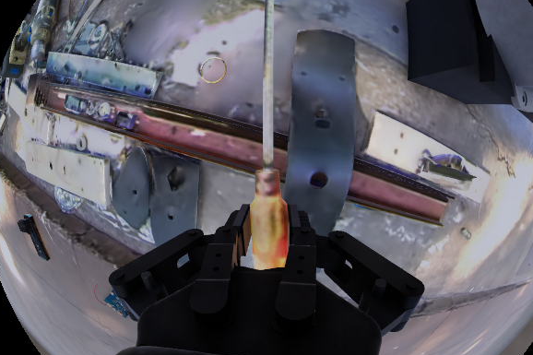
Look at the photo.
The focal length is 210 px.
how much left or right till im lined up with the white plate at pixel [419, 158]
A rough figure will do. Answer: 0.21 m right.
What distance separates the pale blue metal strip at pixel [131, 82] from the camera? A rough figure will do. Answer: Approx. 0.22 m.
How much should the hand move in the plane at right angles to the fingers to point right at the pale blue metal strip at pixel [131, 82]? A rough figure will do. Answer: 0.20 m left, 0.14 m up.
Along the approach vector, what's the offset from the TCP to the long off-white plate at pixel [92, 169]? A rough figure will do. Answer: Approx. 0.10 m.
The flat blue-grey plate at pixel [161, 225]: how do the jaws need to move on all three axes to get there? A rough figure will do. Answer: 0.18 m left, 0.08 m down, 0.11 m forward.
